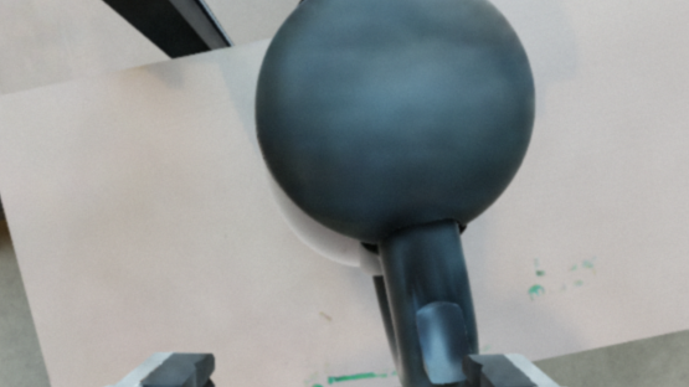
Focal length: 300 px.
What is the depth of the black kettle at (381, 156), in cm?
11.5
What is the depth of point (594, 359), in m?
1.101
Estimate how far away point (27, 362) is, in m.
1.088
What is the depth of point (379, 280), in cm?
26.0
